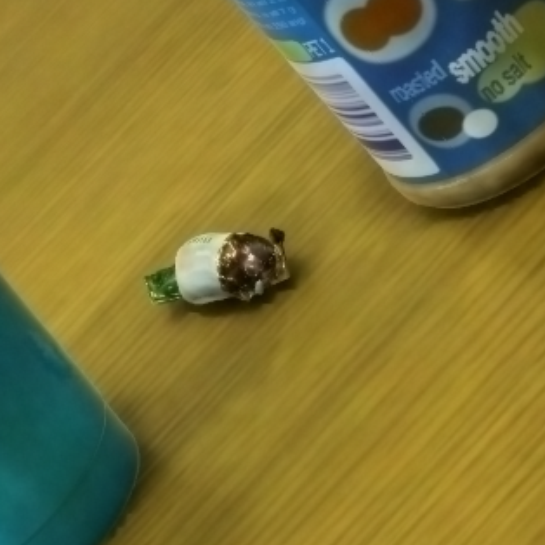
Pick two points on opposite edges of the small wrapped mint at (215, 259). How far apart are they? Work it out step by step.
Physical span ≈ 1.8 cm
Endpoints: (213, 232), (218, 300)
Apparent span = √((218 - 213)² + (300 - 232)²) = 68 px
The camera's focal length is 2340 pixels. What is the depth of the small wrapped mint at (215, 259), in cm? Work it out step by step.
Depth = focal length × physical span / apparent span = 2340 × 1.8 / 68 = 61.9 cm
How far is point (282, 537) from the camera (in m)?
0.532
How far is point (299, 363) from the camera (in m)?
0.581
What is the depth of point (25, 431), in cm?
56.6
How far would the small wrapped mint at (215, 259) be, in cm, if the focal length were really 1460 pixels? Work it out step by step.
Depth = focal length × physical span / apparent span = 1460 × 1.8 / 68 = 38.6 cm
